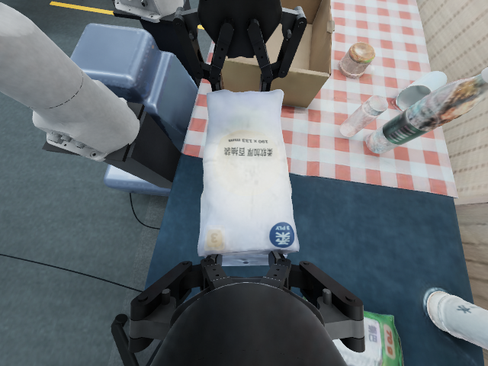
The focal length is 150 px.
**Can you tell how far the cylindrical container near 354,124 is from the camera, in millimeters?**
387 mm

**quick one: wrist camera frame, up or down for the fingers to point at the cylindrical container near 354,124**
up

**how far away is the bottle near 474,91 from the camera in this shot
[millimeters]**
242 mm

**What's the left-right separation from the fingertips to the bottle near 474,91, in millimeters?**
right by 358 mm

